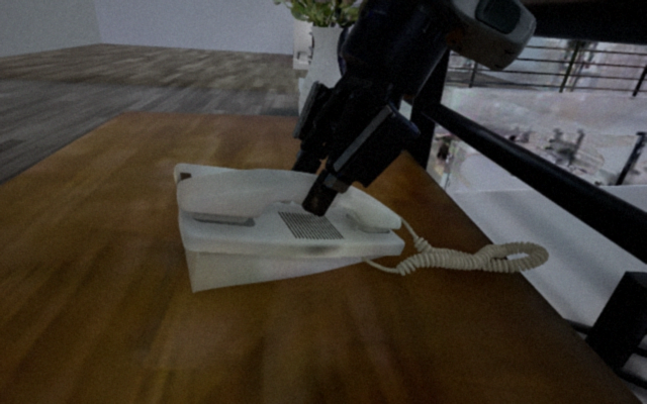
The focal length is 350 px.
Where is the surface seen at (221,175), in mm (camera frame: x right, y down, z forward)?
(-82, -22, 282)

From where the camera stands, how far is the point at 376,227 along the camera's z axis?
0.34 m

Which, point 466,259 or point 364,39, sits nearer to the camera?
point 364,39

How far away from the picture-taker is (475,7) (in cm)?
24.1

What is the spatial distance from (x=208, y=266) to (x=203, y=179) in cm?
7.1

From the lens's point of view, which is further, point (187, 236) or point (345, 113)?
point (345, 113)

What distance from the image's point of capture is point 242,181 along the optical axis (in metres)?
0.27

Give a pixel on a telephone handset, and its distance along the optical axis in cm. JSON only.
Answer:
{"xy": [201, 199], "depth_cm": 25.3}

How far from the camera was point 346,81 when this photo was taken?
30.7 cm

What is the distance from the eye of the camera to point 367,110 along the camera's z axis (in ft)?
0.87

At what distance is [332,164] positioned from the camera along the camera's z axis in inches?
10.72

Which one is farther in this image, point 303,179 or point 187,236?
point 303,179

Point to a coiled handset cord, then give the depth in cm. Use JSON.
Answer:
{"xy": [492, 250], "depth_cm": 34.3}

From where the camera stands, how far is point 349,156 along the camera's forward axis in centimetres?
25.1

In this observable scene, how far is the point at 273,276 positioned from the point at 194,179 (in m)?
0.11

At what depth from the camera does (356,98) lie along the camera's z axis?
273 mm

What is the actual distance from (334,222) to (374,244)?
46 millimetres

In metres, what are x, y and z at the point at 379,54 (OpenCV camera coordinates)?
(0.041, -0.108, 0.255)

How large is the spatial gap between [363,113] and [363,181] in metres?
0.05
